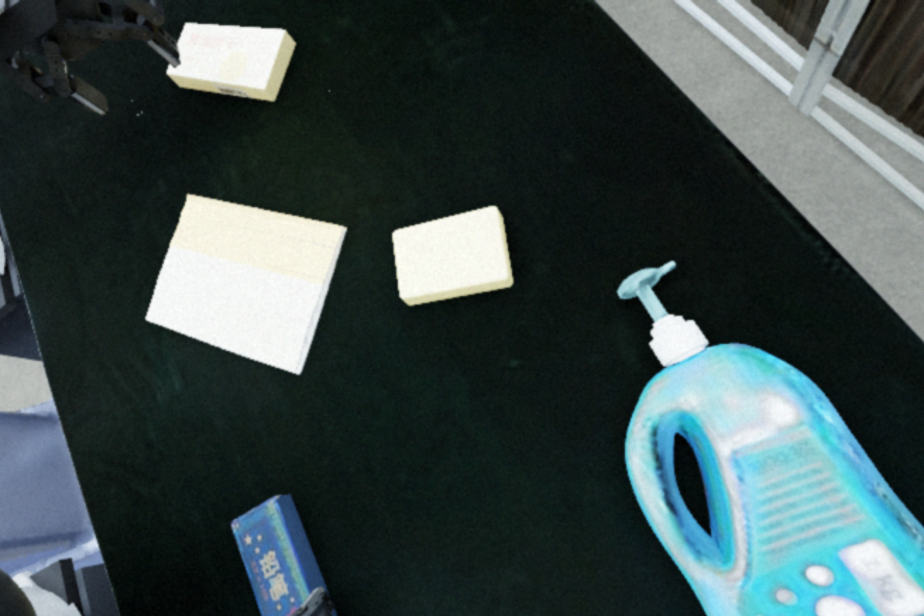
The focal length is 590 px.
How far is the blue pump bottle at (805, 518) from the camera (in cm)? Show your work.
True size ≈ 13.1 cm
Opposite edges: (692, 588), (880, 474)
Size in the image = √((880 − 692)² + (588 − 474)²) = 220 px
Distance from the camera = focal length × true size ÷ size in the image = 590 × 13.1 ÷ 220 = 35.1 cm
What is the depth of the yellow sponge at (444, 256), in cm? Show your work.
True size ≈ 10.0 cm
Opposite edges: (396, 266), (507, 245)
Size in the image = √((507 − 396)² + (266 − 245)²) = 113 px
Distance from the camera = focal length × true size ÷ size in the image = 590 × 10.0 ÷ 113 = 52.2 cm
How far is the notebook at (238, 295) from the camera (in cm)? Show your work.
True size ≈ 15.3 cm
Opposite edges: (222, 348), (266, 210)
Size in the image = √((266 − 222)² + (348 − 210)²) = 145 px
Distance from the camera = focal length × true size ÷ size in the image = 590 × 15.3 ÷ 145 = 62.3 cm
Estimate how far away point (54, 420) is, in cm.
87.0
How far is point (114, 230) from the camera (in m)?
0.713
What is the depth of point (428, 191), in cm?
56.4
